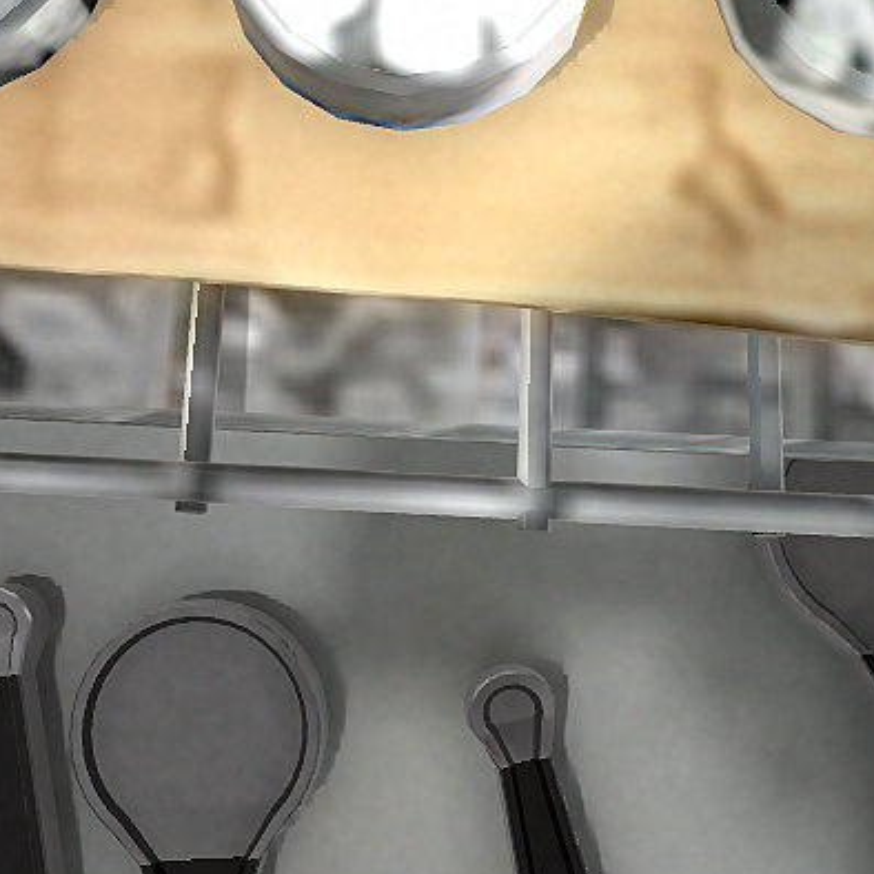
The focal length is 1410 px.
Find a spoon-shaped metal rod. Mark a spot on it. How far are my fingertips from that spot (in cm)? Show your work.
Where the fingertips would meet: at (294, 621), depth ≈ 10.0 cm
Spoon-shaped metal rod: at (185, 717), depth ≈ 30.8 cm
Forward = object depth - fingertip depth = 30.8 - 10.0 = 20.8 cm
Right of the fingertips ≈ -3.5 cm
Down from the fingertips ≈ 6.6 cm
Total distance = √(forward² + right² + down²) = √(20.8² + (-3.5)² + 6.6²) = 22.1 cm
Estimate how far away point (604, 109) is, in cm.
20.6
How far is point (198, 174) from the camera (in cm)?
20.5
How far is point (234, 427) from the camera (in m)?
0.242
